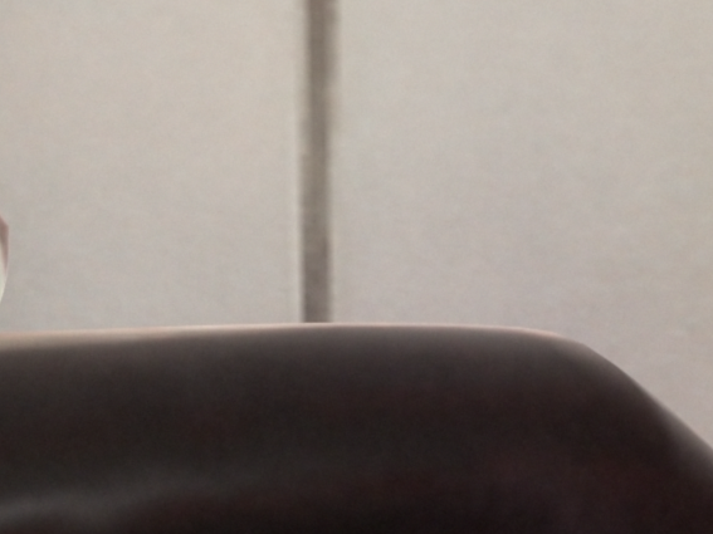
Q1. Let me know the depth of the surface at 9,337. Tell me briefly.
A1. Approximately 6.4 cm.

Q2. What's the camera's distance to the surface at 613,378? Tell me briefly.
A2. Maybe 6.3 cm.

Q3. From the camera, how far is the surface at 663,513? Tell me briefly.
A3. 5.9 cm, roughly.

Q4. What distance separates the surface at 616,402 from the camera? Tell me briefly.
A4. About 6.1 cm.

Q5. From this vantage point, how far off is the surface at 387,361? Tell me briefly.
A5. Depth: 6.2 cm.

Q6. Find the distance between the surface at 540,337 and the camera. Tell me briefly.
A6. 6.8 cm from the camera.

Q7. the depth at the surface at 171,342? Answer in a sentence.
A7. The surface at 171,342 sits about 6.3 cm away.

